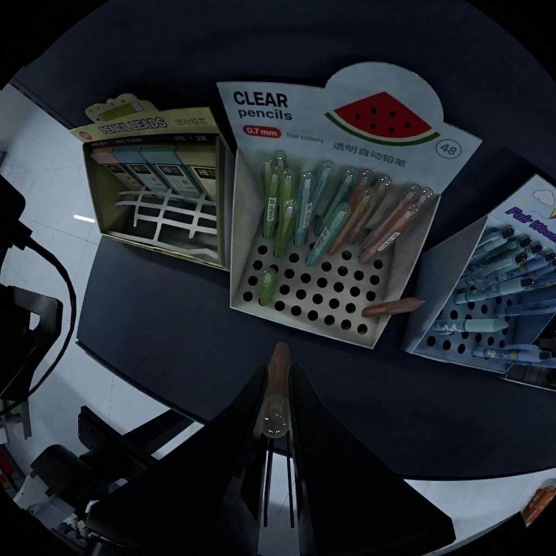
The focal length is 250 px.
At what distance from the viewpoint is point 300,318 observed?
0.818 ft

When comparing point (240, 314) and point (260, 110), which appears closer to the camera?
point (260, 110)

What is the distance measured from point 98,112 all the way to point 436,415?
0.51m

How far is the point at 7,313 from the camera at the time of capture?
0.08 metres

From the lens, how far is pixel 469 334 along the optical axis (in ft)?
0.71

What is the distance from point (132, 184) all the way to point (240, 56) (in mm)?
268

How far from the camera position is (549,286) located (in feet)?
0.52

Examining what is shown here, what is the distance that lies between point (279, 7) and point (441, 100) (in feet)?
0.33

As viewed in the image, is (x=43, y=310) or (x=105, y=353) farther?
(x=105, y=353)

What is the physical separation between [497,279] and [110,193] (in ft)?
1.68

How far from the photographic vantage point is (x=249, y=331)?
289mm

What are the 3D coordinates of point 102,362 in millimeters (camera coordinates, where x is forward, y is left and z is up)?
(315, 283, -137)

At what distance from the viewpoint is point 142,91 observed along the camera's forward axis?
0.502 ft

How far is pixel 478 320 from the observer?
0.500 feet

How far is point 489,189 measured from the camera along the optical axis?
5.60 inches

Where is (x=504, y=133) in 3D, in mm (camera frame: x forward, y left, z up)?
(88, -140, 89)

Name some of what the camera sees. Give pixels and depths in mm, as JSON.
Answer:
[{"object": "green pencil", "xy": [270, 209], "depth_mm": 207}, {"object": "blue pen", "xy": [534, 354], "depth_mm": 123}, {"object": "turquoise pencil", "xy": [302, 193], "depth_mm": 171}]

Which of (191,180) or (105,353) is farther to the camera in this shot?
(105,353)
